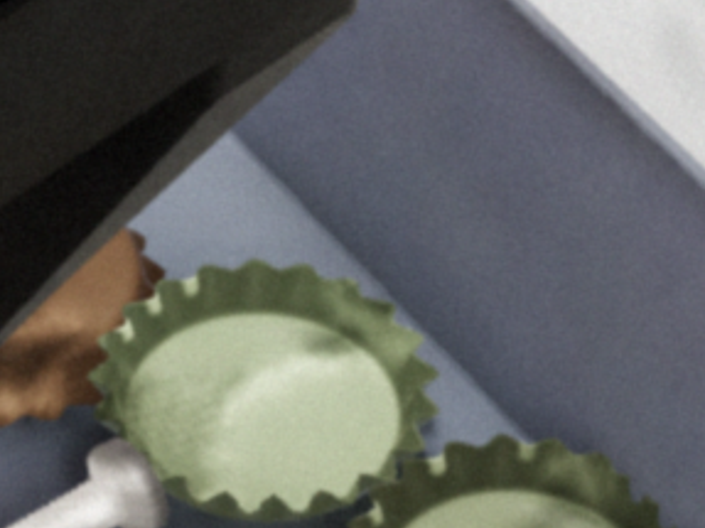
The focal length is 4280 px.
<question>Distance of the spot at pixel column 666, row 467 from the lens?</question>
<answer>about 38.5 centimetres</answer>
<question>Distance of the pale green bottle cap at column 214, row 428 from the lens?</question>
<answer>about 39.8 centimetres</answer>
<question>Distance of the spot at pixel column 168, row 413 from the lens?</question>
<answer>about 39.9 centimetres</answer>
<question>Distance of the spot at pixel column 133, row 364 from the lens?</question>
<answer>about 40.1 centimetres</answer>
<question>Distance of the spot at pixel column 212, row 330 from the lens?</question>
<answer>about 40.5 centimetres</answer>
